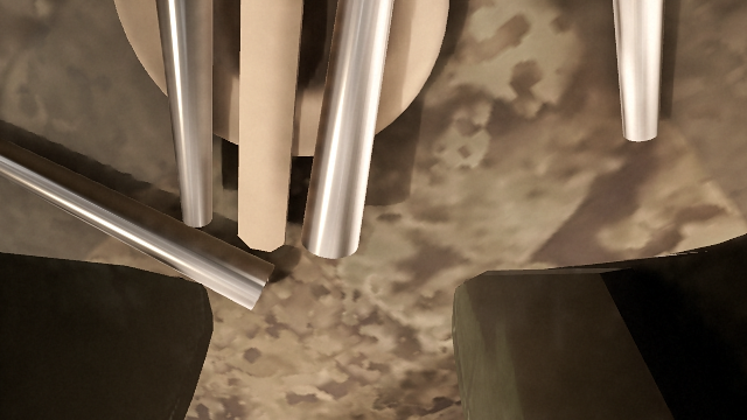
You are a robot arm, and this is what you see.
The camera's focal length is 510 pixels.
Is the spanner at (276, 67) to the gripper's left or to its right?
Left
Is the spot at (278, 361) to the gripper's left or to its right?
Left
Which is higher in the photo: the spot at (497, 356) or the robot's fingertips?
The robot's fingertips
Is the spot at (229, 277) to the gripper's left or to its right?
Left
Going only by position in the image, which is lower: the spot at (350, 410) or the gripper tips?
The spot at (350, 410)
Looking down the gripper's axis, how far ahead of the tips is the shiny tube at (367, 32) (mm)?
76 mm
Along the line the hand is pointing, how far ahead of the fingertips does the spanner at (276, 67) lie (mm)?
90 mm
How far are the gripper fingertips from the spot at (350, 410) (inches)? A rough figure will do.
8 in
